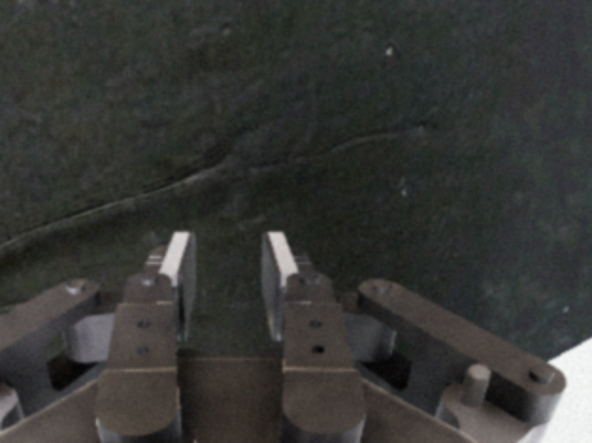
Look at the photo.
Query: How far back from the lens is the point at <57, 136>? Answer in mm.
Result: 241 mm.
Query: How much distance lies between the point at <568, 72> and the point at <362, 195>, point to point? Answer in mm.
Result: 183 mm or so.
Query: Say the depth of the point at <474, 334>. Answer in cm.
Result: It's 9.3 cm away.
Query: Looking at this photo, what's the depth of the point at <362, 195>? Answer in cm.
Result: The point at <362, 195> sits about 28.1 cm away.
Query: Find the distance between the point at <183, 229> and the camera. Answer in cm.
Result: I'd say 27.1 cm.
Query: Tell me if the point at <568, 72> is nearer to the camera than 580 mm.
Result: yep
